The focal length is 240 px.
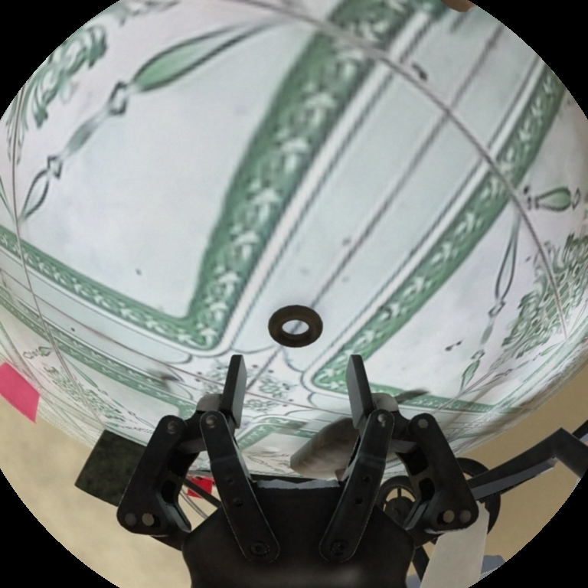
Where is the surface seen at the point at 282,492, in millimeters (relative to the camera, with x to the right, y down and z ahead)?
(-4, 72, 64)

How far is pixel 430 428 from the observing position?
0.258ft

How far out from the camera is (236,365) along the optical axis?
0.386 feet

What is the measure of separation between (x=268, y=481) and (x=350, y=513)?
1.28 inches

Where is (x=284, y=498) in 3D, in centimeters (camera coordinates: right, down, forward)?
(-0.3, 7.3, 6.2)

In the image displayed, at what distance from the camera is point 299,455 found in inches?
12.93

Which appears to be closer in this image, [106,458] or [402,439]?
[402,439]

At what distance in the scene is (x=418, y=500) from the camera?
0.067m

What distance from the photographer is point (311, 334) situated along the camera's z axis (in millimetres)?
168

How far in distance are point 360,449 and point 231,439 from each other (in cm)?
5.2

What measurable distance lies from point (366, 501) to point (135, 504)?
85 millimetres

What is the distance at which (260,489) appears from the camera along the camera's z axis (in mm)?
65

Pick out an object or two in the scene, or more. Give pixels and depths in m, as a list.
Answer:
- dark ring [289, 340]: 0.174 m

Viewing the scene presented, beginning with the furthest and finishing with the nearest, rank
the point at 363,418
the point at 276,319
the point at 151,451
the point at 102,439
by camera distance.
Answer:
the point at 102,439 → the point at 276,319 → the point at 363,418 → the point at 151,451

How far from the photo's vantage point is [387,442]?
0.253ft

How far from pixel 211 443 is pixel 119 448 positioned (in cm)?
75.7

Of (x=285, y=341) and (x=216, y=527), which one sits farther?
(x=285, y=341)

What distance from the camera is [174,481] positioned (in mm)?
72
